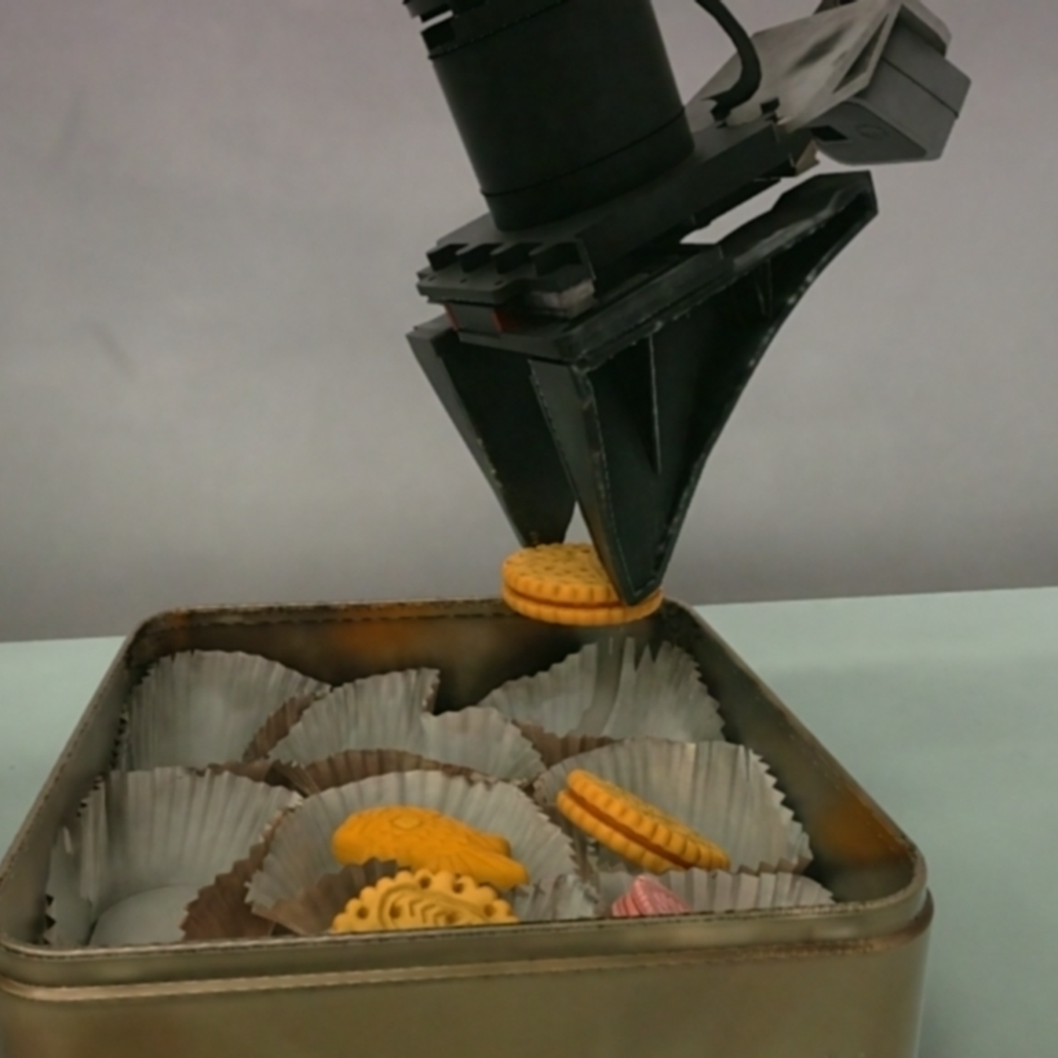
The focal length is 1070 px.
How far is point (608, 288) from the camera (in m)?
0.263
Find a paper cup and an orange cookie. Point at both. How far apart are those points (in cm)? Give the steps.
Paper cup: pixel (200, 723), depth ≈ 36.7 cm
Orange cookie: pixel (666, 845), depth ≈ 26.7 cm
Offset in the image plane ≈ 13.9 cm
Depth offset = 36.7 − 26.7 = 10.0 cm
Distance = √(offset in the image plane² + depth offset²) = √(13.9² + 10.0²) = 17.1 cm
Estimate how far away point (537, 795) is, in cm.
30.5
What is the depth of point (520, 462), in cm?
33.2
